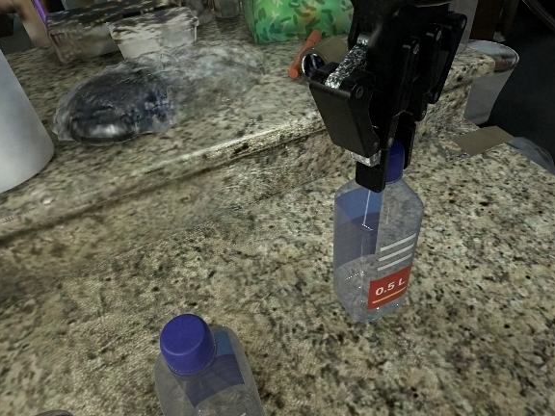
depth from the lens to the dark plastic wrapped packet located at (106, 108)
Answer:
50.3 cm
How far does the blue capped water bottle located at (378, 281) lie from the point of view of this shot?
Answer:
33.8 cm
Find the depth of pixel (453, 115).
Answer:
64.1 cm
